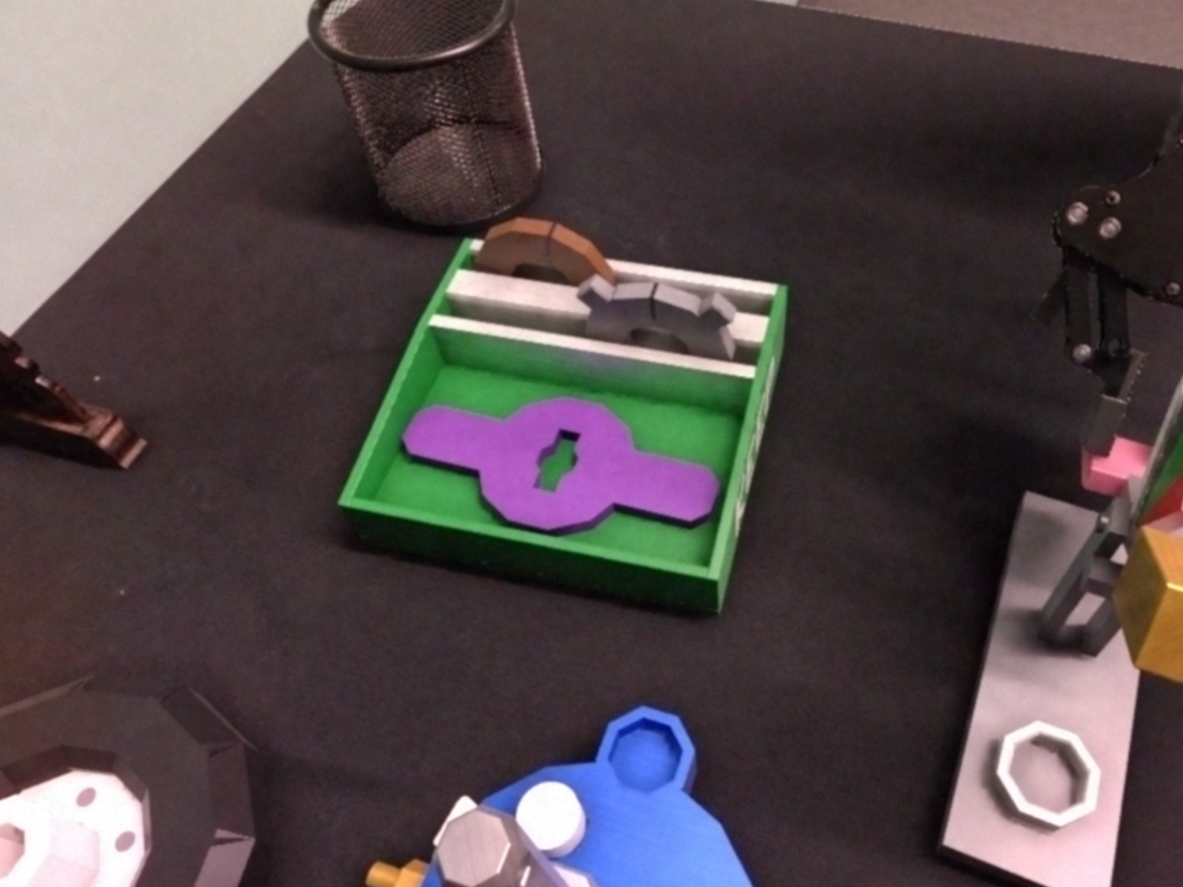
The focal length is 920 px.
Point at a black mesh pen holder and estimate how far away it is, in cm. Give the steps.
Pixel: (479, 193)
Opposite edges: (349, 113), (523, 83)
Apparent size = √((523 − 349)² + (113 − 83)²) = 177 px
Real size ≈ 7.9 cm
Depth = focal length × real size / apparent size = 920 × 7.9 / 177 = 41.1 cm
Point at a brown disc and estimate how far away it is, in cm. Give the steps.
Pixel: (517, 240)
Opposite edges: (483, 243), (605, 260)
Apparent size = √((605 − 483)² + (260 − 243)²) = 123 px
Real size ≈ 4.9 cm
Depth = focal length × real size / apparent size = 920 × 4.9 / 123 = 36.7 cm
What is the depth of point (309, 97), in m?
0.523
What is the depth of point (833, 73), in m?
0.524
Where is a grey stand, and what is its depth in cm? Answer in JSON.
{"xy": [1045, 639], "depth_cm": 31.0}
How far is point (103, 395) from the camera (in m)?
0.399
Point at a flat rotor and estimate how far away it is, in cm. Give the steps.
Pixel: (675, 317)
Opposite edges: (586, 305), (728, 328)
Apparent size = √((728 − 586)² + (328 − 305)²) = 144 px
Real size ≈ 5.4 cm
Depth = focal length × real size / apparent size = 920 × 5.4 / 144 = 34.5 cm
